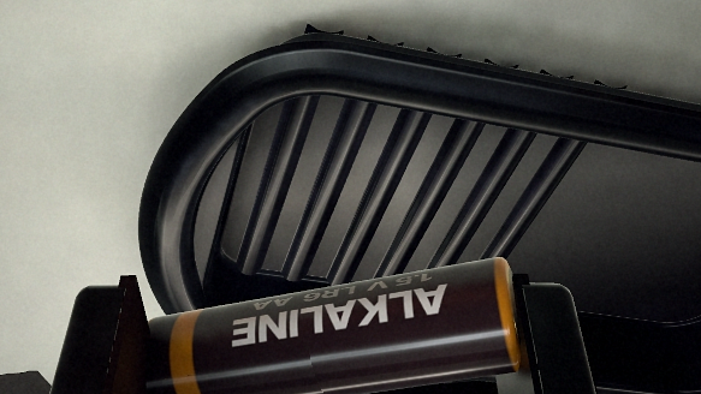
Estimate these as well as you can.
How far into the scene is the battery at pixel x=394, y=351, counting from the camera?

10.9 centimeters

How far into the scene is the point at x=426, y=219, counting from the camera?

31.8 centimeters

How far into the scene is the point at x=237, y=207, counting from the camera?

31.3 centimeters

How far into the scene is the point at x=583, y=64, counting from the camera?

26.5 centimeters

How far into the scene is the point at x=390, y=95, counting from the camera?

23.2 centimeters

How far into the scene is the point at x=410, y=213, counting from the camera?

31.7 centimeters

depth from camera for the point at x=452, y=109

23.6 centimeters

